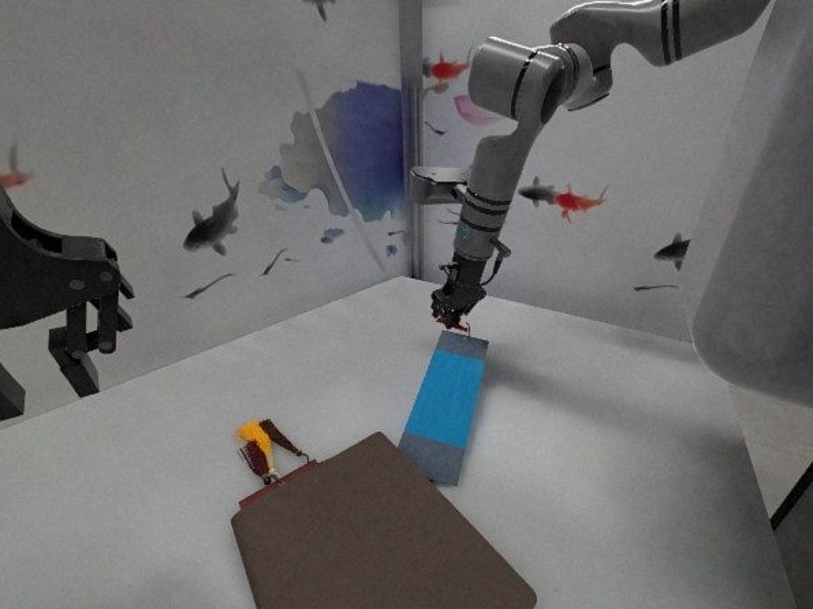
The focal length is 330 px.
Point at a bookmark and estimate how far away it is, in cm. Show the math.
Location: (458, 366)
Edge pixels: (417, 394), (474, 407)
Apparent size = √((474 − 417)² + (407 − 394)²) = 58 px
Actual size ≈ 7.1 cm
Distance = focal length × actual size / apparent size = 330 × 7.1 / 58 = 40.4 cm
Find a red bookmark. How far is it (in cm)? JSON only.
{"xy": [254, 451], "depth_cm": 35.2}
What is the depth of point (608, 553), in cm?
27.5
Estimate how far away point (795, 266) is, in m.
0.15
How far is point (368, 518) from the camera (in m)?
0.28
